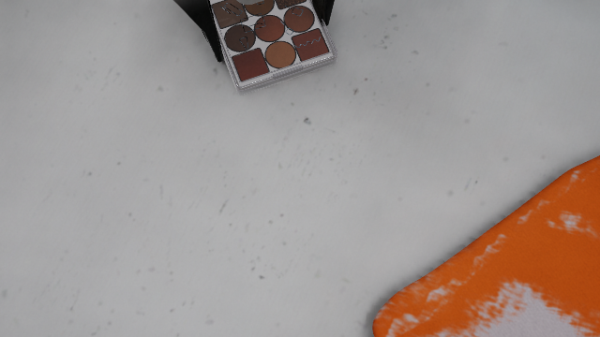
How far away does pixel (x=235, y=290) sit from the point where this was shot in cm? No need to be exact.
44 centimetres
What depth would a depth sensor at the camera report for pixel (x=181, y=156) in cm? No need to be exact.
47 centimetres
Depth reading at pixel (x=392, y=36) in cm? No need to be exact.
50 centimetres
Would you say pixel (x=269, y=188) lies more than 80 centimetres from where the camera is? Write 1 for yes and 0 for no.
0
